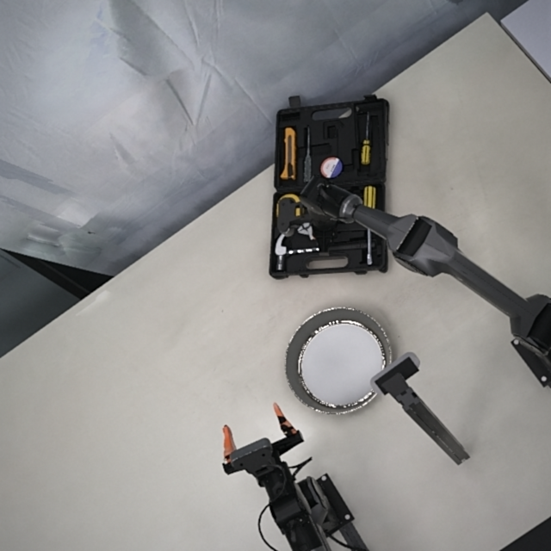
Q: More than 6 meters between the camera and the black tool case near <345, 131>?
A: No
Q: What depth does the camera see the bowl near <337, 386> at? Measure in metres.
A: ~2.32 meters
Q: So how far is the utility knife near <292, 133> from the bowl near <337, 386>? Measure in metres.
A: ~0.61 meters
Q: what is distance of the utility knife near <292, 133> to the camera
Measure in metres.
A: ~2.52 meters
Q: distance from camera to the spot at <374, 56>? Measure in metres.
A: ~2.57 meters
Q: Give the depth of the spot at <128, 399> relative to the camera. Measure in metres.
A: ~2.46 meters
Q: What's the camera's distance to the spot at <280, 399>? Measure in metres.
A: ~2.35 meters
